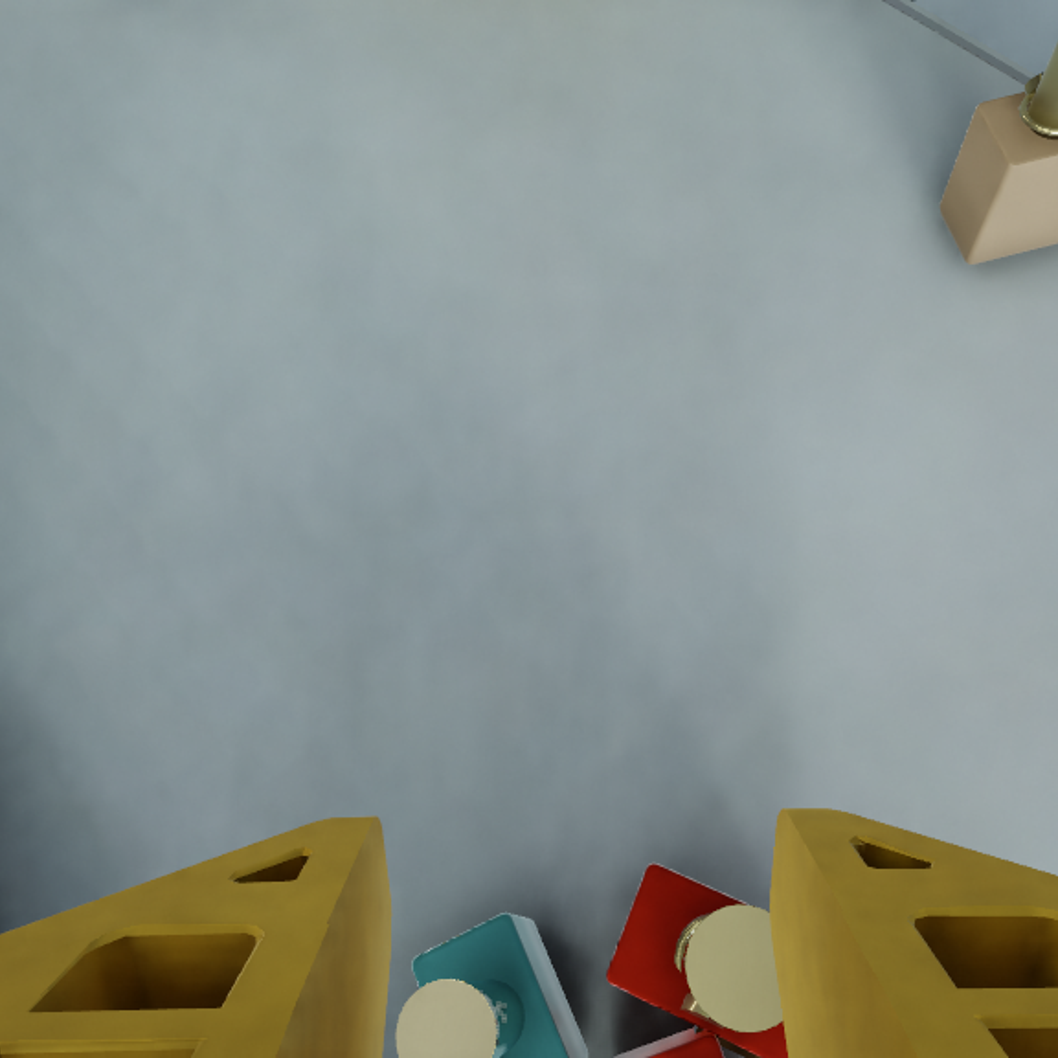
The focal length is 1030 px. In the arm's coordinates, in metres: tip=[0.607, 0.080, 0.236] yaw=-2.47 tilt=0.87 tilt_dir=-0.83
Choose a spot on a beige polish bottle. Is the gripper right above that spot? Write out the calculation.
Beige polish bottle: pixel (1025, 190)
Going straight down, the gripper lands at: (628, 910)
Gap right in the image ≈ 0.105 m
Gap up in the image ≈ 0.164 m
Image right, in the arm's axes = (cos(yaw), sin(yaw)) = (cos(-2.47), sin(-2.47)) = (-0.783, -0.622)
Image up, in the arm's axes = (-sin(yaw), cos(yaw)) = (0.622, -0.783)
Move = gap right · image right + gap up · image up = 0.105 · (-0.783, -0.622) + 0.164 · (0.622, -0.783) = (0.020, -0.194) m
Target = tip + move = (0.607, 0.080) + (0.020, -0.194) = (0.627, -0.114) m
Length of the move = √(0.020² + (-0.194)²) = 0.195 m
Lined up (within 0.02 m)? 0.195 ≥ 0.02, so no
